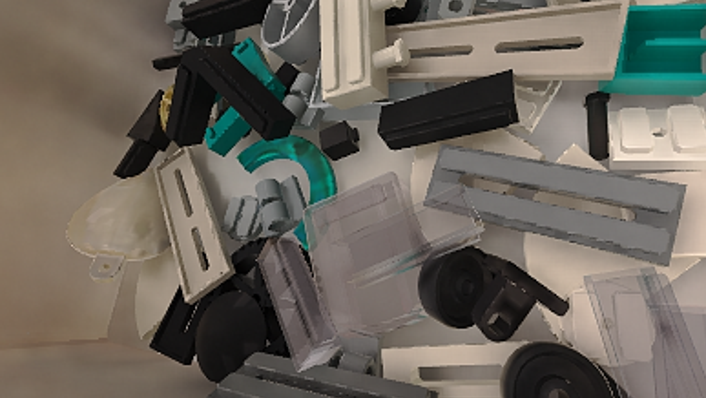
| the grey slotted bar seen at (560, 221) or the white brick seen at (343, 4) farther away | The white brick |
| estimated depth of the spot at (648, 11) | 66 mm |
| sensor-to-teal plastic block seen at (654, 62) distance | 71 mm |
| distance from camera to the black brick seen at (405, 128) | 83 mm |
| the slotted rectangular bar seen at (544, 28) distance from lens | 73 mm |
